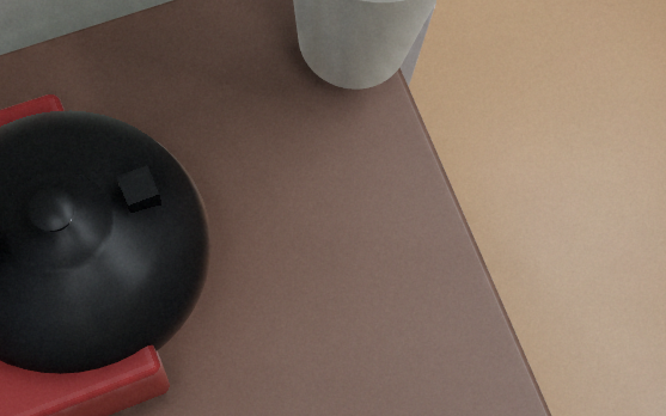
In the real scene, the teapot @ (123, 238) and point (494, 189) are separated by 747 mm, point to point.
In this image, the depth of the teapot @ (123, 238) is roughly 468 mm.
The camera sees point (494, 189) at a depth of 1179 mm.
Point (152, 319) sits 473 mm from the camera.
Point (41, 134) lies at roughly 482 mm from the camera.
